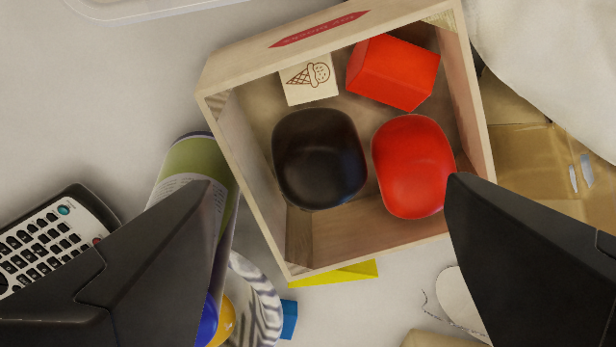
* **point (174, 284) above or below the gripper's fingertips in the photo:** below
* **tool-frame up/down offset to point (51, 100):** down by 0.05 m
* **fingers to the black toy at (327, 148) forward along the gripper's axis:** 0.15 m
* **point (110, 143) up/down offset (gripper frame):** down by 0.08 m
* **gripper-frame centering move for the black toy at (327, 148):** right by 0.01 m, down by 0.06 m
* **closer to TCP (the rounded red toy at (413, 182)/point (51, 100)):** the rounded red toy at (413, 182)
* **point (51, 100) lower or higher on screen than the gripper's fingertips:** higher
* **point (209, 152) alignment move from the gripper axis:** left by 0.05 m, down by 0.07 m
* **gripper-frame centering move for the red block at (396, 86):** right by 0.05 m, down by 0.03 m
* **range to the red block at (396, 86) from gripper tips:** 0.17 m
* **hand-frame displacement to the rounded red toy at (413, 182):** right by 0.06 m, down by 0.08 m, forward by 0.15 m
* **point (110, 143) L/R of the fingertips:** left
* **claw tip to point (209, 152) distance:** 0.20 m
